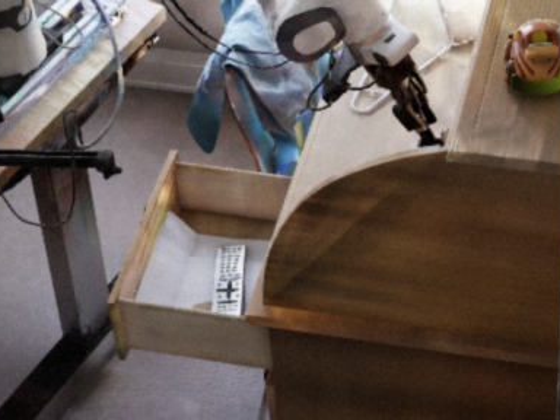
What's the distance to the open desk drawer at [193, 199] from the camera position? Roughly is fine. Tell me briefly.
The distance between the lens and the open desk drawer at [193, 199] is 3.4 metres.

Quick one: depth of the spot at [375, 130]? Roughly is fine. Tell me briefly.
The distance between the lens and the spot at [375, 130] is 3.3 metres.

Estimate the real-world distance between the spot at [290, 390] and the remote control at [234, 295]. Roughly is fine. Tell me briefly.
distance from the spot at [290, 390] to the remote control at [234, 295] is roughly 0.2 metres

What distance separates the remote control at [234, 295] from the camera? Roughly is fine. Tell me briefly.
The remote control at [234, 295] lies at roughly 3.2 metres from the camera.

Find the depth of the spot at [290, 390]. Roughly is fine. Tell me briefly.
The range from the camera to the spot at [290, 390] is 3.1 metres.

How far away from the viewer does the spot at [95, 250] sit? Roughly is fine. Tell me briefly.
Relative to the camera, the spot at [95, 250] sits at a depth of 3.8 metres.

What's the range from the camera to the spot at [91, 200]? Roughly is fine. Tell me briefly.
From the lens, the spot at [91, 200] is about 3.7 metres away.

From the camera, how far is the spot at [327, 50]? Roughly is fine. Tell me briefly.
The camera sees the spot at [327, 50] at a depth of 3.0 metres.

